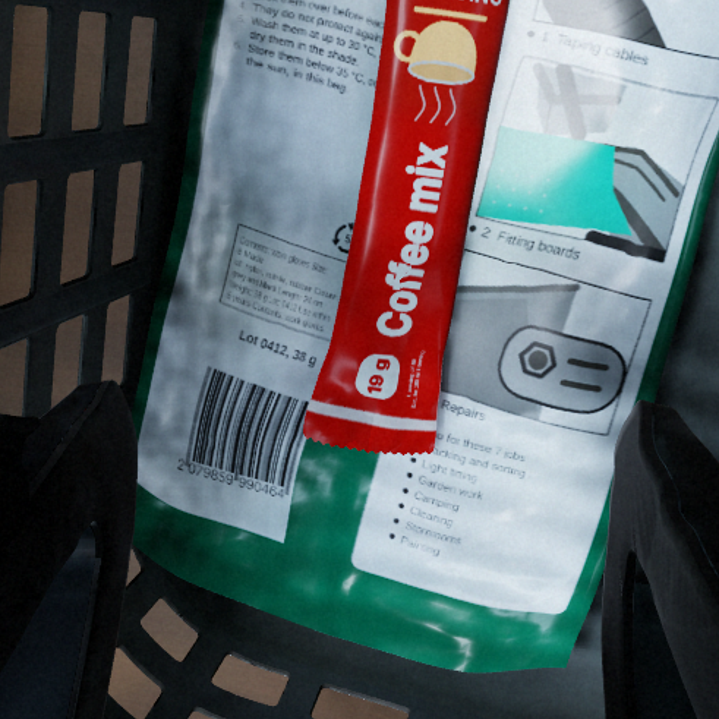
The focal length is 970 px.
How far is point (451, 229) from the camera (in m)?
0.240
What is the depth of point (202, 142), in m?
0.247
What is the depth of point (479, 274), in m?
0.248
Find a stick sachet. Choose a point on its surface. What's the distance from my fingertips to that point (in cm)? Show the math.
Where the fingertips would meet: at (366, 438), depth ≈ 10.5 cm
Stick sachet: at (444, 120), depth ≈ 23.2 cm
Ahead = object depth - fingertip depth = 23.2 - 10.5 = 12.7 cm
Right of the fingertips ≈ 2.1 cm
Down from the fingertips ≈ -5.5 cm
Straight-line distance = √(ahead² + right² + down²) = √(12.7² + 2.1² + (-5.5)²) = 14.0 cm
